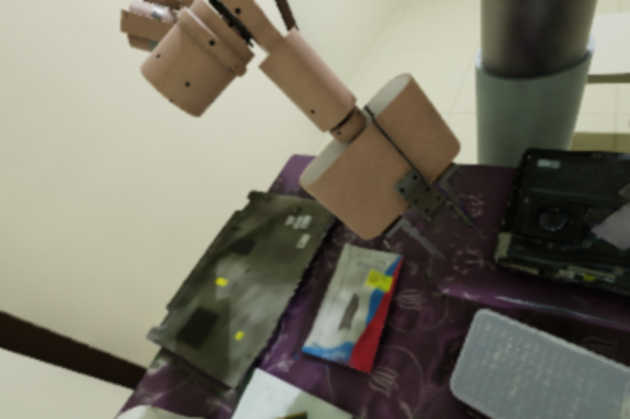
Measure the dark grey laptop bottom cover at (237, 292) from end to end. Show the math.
Actual span ≈ 31.3 cm
Endpoints: (191, 362), (301, 198)
Apparent span = √((301 - 191)² + (362 - 198)²) = 197 px
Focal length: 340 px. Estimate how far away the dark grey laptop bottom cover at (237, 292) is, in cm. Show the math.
Distance = focal length × actual span / apparent span = 340 × 31.3 / 197 = 54.0 cm
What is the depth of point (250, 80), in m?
1.554
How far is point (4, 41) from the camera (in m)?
0.853
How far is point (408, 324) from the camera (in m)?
0.425
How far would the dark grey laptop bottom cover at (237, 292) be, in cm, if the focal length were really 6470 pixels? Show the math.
Distance = focal length × actual span / apparent span = 6470 × 31.3 / 197 = 1028.0 cm
